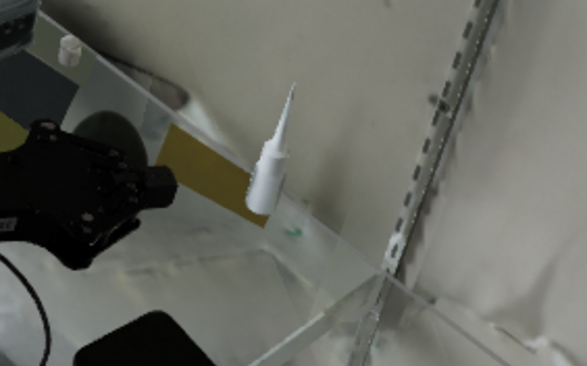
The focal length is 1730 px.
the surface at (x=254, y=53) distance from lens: 126 centimetres
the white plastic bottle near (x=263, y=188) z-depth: 125 centimetres
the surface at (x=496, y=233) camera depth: 118 centimetres
